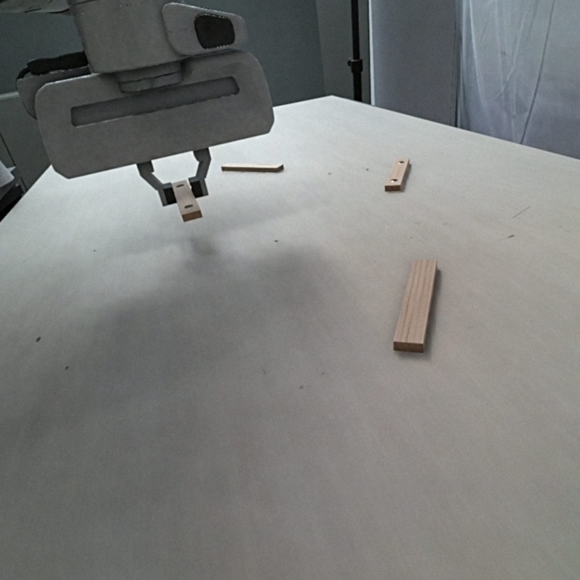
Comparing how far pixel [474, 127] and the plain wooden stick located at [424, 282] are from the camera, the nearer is the plain wooden stick located at [424, 282].
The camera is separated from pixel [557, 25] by 25 inches.
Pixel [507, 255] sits 14 inches from the camera.
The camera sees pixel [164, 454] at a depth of 9 inches.
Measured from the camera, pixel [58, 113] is 15 inches away.
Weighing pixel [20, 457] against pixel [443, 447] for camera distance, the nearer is pixel [443, 447].
